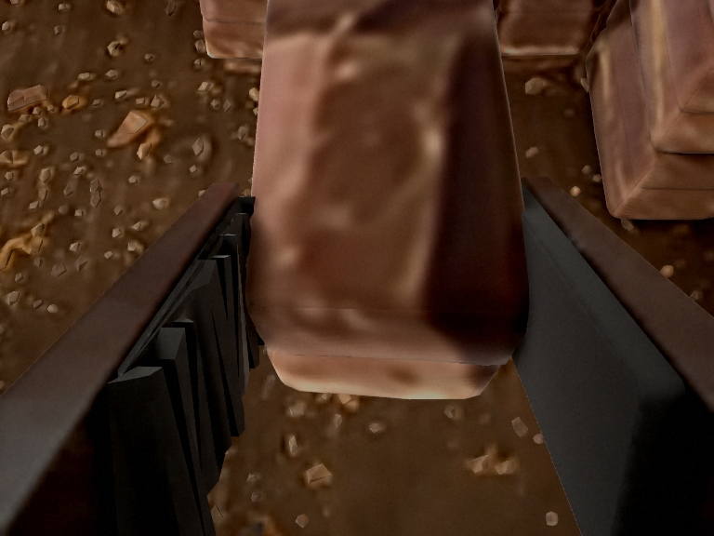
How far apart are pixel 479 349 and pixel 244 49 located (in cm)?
14.6

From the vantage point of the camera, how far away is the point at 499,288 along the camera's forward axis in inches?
2.68

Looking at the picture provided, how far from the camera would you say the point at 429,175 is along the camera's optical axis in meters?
0.075

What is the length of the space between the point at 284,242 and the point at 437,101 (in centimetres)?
2.8

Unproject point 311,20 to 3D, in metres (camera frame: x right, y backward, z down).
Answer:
(-0.007, -0.086, -0.036)

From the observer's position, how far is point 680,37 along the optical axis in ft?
0.431

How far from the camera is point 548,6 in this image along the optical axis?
17.4 cm

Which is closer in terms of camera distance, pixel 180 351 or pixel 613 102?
pixel 180 351

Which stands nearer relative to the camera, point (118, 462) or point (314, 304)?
point (118, 462)

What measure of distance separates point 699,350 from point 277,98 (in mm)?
60

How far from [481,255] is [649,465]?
0.032 meters

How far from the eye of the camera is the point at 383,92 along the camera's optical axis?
0.080 m

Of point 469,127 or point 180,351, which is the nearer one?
point 180,351

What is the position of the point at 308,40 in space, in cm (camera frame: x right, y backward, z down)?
(-0.7, -8.5, -3.2)

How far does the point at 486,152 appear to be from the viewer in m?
0.075

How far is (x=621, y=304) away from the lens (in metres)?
0.050

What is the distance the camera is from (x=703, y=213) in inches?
6.61

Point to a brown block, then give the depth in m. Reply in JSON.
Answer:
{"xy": [394, 252], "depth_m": 0.071}
